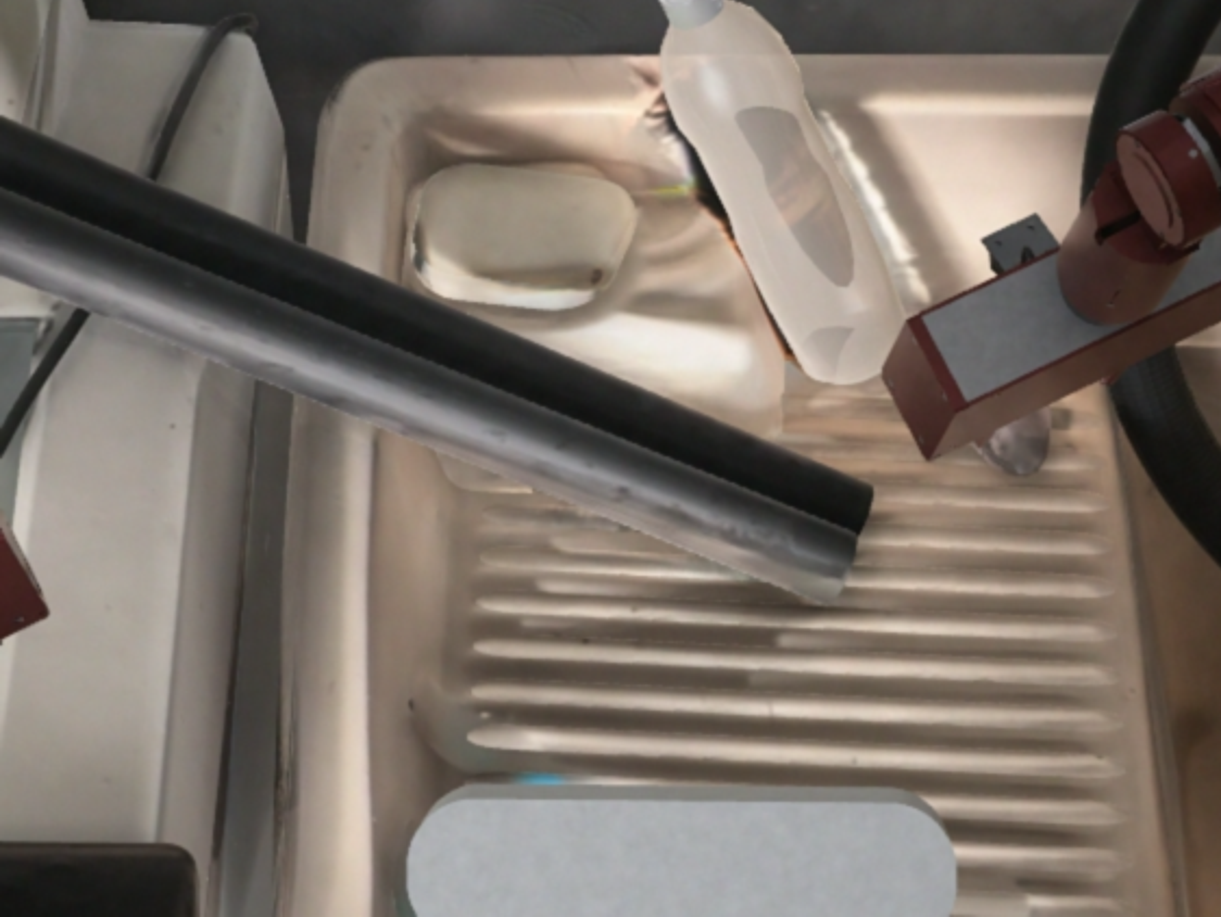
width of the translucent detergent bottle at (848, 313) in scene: 0.05 m
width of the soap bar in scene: 0.09 m
